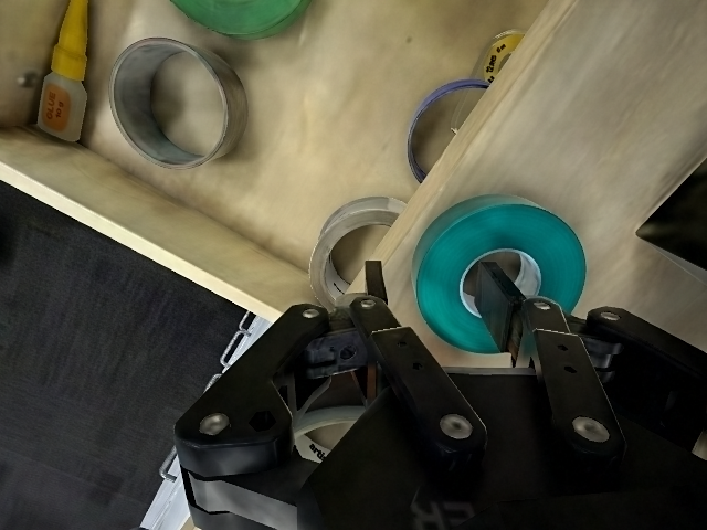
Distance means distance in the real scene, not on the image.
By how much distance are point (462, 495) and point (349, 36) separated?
0.30m

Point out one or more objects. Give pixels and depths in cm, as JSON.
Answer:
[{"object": "tape roll", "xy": [390, 207], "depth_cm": 29.5}, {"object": "blue tape", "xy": [474, 83], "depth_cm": 25.9}, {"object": "teal tape", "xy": [484, 221], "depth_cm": 15.6}]

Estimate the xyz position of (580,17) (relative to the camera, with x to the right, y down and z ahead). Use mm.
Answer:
(86, -94, 145)

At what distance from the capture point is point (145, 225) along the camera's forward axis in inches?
10.86

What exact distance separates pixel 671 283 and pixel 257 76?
0.969 ft

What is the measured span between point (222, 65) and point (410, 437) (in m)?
0.28

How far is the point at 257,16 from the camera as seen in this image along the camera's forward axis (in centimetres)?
25.6

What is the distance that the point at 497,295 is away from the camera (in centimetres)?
14.3

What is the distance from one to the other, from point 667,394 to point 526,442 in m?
0.05

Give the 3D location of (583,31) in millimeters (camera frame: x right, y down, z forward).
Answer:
(88, -89, 147)

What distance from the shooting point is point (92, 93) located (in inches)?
11.91

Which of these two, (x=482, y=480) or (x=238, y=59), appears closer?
(x=482, y=480)

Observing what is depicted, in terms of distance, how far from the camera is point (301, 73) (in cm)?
29.3

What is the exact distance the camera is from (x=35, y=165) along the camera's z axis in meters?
0.26

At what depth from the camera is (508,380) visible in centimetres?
9.5

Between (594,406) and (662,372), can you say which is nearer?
(594,406)

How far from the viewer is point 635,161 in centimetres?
16.6
